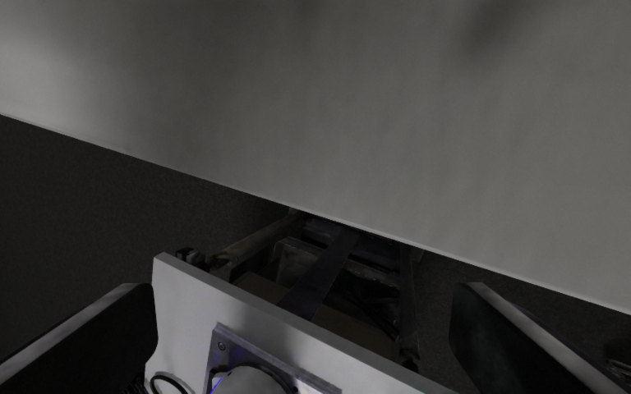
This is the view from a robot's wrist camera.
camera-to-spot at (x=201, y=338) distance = 47.3cm
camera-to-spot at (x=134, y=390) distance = 56.5cm
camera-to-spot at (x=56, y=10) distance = 23.4cm
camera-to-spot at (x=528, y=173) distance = 13.5cm
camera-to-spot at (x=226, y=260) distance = 58.7cm
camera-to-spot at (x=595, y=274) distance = 13.3cm
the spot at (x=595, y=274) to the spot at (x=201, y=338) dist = 56.6cm
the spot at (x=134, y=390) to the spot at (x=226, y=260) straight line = 37.1cm
